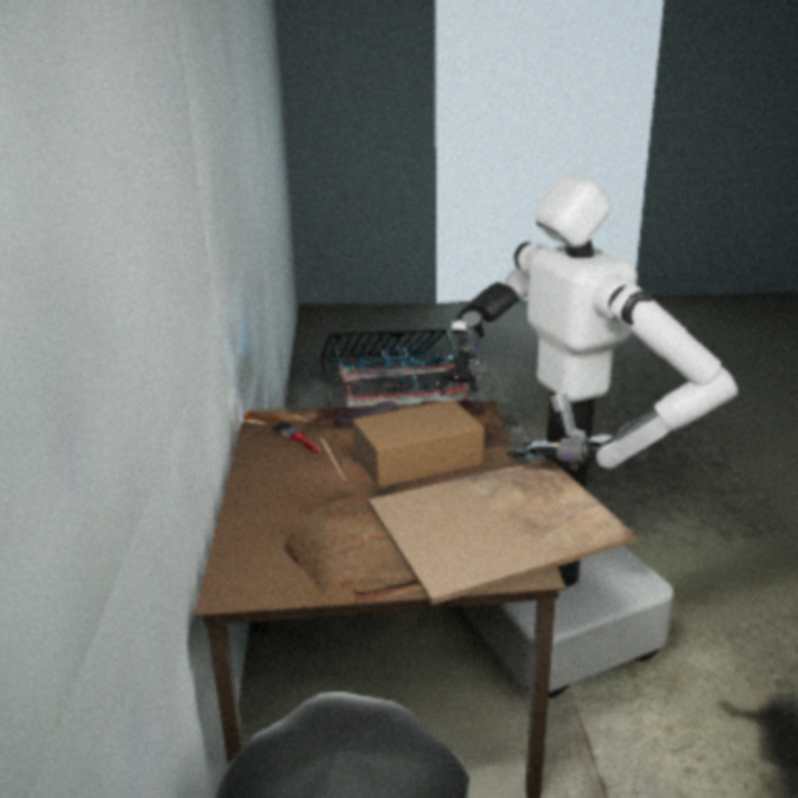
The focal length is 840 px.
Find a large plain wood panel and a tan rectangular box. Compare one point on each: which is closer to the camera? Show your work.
Large plain wood panel: at (566, 526), depth ≈ 202.2 cm
Tan rectangular box: at (443, 439), depth ≈ 223.3 cm
Comparison: 202.2 < 223.3
Closer: large plain wood panel
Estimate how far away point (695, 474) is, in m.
3.736
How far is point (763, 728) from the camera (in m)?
2.393
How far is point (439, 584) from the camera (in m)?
1.817
